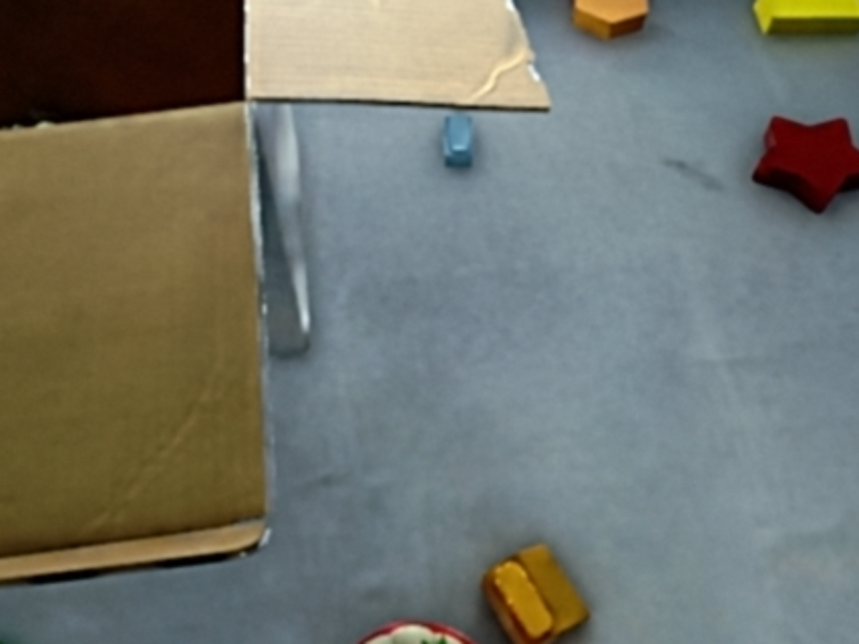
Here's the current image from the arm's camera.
the yellow block at 825,19 vs the red star at 803,164 farther: yellow block
the yellow toy block at 532,610 measured width (metres): 0.03
camera depth of the yellow toy block at 532,610 (metres): 0.30
